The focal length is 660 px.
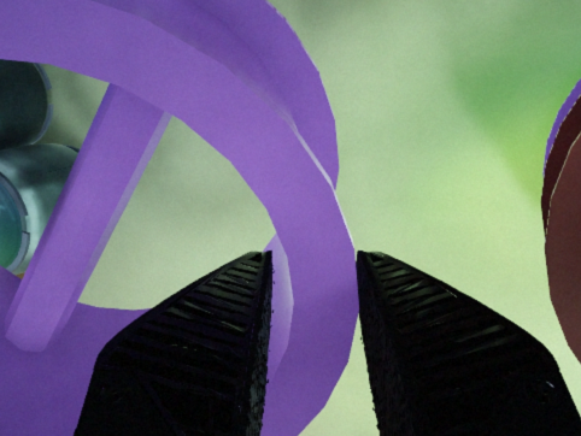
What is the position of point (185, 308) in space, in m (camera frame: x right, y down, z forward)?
(-0.020, 0.017, 0.126)

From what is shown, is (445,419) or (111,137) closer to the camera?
(445,419)

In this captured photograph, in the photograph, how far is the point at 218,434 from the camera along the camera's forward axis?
9.8 centimetres

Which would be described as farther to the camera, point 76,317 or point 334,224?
point 76,317

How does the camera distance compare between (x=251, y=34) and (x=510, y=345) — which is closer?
(x=510, y=345)

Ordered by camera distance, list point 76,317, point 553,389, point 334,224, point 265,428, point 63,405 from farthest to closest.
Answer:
point 76,317 → point 63,405 → point 265,428 → point 334,224 → point 553,389

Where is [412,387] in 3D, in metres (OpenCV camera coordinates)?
(0.019, 0.027, 0.106)

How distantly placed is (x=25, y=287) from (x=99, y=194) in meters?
0.043

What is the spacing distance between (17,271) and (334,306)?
21.1 cm

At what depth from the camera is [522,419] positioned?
0.328ft

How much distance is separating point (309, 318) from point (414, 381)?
43 mm

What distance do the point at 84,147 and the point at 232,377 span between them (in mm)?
91

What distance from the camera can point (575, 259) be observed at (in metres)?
0.166

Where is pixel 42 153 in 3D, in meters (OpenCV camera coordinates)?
(-0.119, -0.031, 0.318)

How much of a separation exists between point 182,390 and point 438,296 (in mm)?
53

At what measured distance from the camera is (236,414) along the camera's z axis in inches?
3.96

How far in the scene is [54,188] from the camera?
30.6 cm

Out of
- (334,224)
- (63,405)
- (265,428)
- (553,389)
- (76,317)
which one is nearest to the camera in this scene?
(553,389)

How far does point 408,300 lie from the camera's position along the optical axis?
0.128 m

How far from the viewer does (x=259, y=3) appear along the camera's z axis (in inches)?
6.86

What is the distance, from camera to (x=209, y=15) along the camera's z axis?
0.170m

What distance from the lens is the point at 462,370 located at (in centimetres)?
10.9
